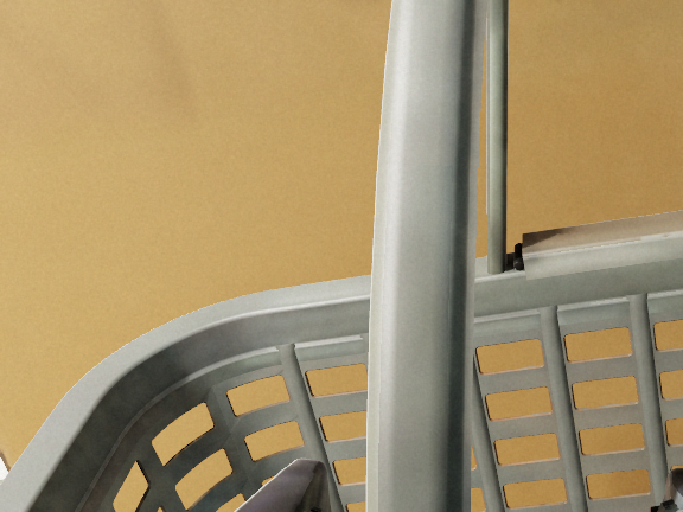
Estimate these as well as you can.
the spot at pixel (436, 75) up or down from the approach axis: up
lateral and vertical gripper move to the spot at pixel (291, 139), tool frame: left: 116 mm and down: 130 mm
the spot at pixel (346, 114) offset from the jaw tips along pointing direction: 414 mm
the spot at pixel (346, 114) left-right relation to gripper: left
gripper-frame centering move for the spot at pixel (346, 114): left: 85 mm and down: 116 mm
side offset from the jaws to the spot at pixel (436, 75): left: 6 mm
